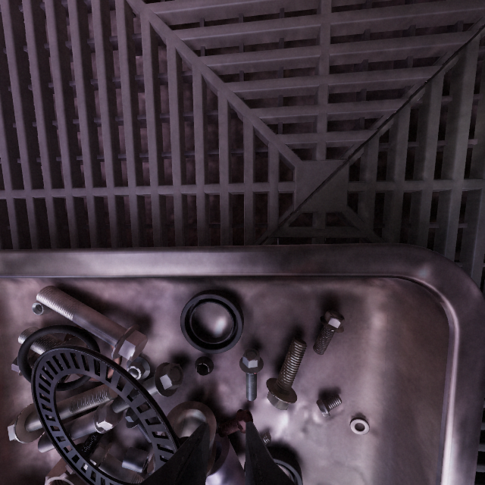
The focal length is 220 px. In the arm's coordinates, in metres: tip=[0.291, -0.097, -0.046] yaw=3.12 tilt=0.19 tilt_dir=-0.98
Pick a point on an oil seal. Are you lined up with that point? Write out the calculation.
Oil seal: pixel (191, 327)
Going straight down, the gripper lands at: (236, 367)
Gap right in the picture ≈ -0.024 m
Gap up in the picture ≈ 0.026 m
Picture right, in the arm's axes = (cos(yaw), sin(yaw)) = (cos(3.12), sin(3.12)) = (-1.000, 0.022)
Picture up, in the arm's axes = (-sin(yaw), cos(yaw)) = (-0.022, -1.000)
Move = gap right * picture right + gap up * picture up = -0.024 * (-1.000, 0.022) + 0.026 * (-0.022, -1.000) = (0.023, -0.027) m
Goal = tip + move = (0.291, -0.097) + (0.023, -0.027) = (0.314, -0.124) m
Length of the move = sqrt(0.023^2 + (-0.027)^2) = 0.035 m
Lined up (within 0.02 m)? 0.035 >= 0.02, so no
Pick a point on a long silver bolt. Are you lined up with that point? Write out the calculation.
Long silver bolt: pixel (126, 345)
Going straight down, the gripper lands at: (236, 367)
Gap right in the picture ≈ -0.054 m
Gap up in the picture ≈ 0.020 m
Picture right, in the arm's axes = (cos(yaw), sin(yaw)) = (cos(3.12), sin(3.12)) = (-1.000, 0.022)
Picture up, in the arm's axes = (-sin(yaw), cos(yaw)) = (-0.022, -1.000)
Move = gap right * picture right + gap up * picture up = -0.054 * (-1.000, 0.022) + 0.020 * (-0.022, -1.000) = (0.054, -0.021) m
Goal = tip + move = (0.291, -0.097) + (0.054, -0.021) = (0.345, -0.118) m
Length of the move = sqrt(0.054^2 + (-0.021)^2) = 0.058 m
Lined up (within 0.02 m)? 0.058 >= 0.02, so no
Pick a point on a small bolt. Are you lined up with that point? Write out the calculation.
Small bolt: pixel (249, 356)
Going straight down, the gripper lands at: (236, 367)
Gap right in the picture ≈ 0.009 m
Gap up in the picture ≈ 0.014 m
Picture right, in the arm's axes = (cos(yaw), sin(yaw)) = (cos(3.12), sin(3.12)) = (-1.000, 0.022)
Picture up, in the arm's axes = (-sin(yaw), cos(yaw)) = (-0.022, -1.000)
Move = gap right * picture right + gap up * picture up = 0.009 * (-1.000, 0.022) + 0.014 * (-0.022, -1.000) = (-0.009, -0.014) m
Goal = tip + move = (0.291, -0.097) + (-0.009, -0.014) = (0.282, -0.111) m
Length of the move = sqrt((-0.009)^2 + (-0.014)^2) = 0.017 m
Lined up (within 0.02 m)? 0.017 < 0.02, so yes
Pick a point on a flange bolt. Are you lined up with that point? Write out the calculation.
Flange bolt: pixel (281, 384)
Going straight down, the gripper lands at: (236, 367)
Gap right in the picture ≈ 0.025 m
Gap up in the picture ≈ 0.002 m
Picture right, in the arm's axes = (cos(yaw), sin(yaw)) = (cos(3.12), sin(3.12)) = (-1.000, 0.022)
Picture up, in the arm's axes = (-sin(yaw), cos(yaw)) = (-0.022, -1.000)
Move = gap right * picture right + gap up * picture up = 0.025 * (-1.000, 0.022) + 0.002 * (-0.022, -1.000) = (-0.025, -0.001) m
Goal = tip + move = (0.291, -0.097) + (-0.025, -0.001) = (0.266, -0.098) m
Length of the move = sqrt((-0.025)^2 + (-0.001)^2) = 0.025 m
Lined up (within 0.02 m)? 0.025 >= 0.02, so no
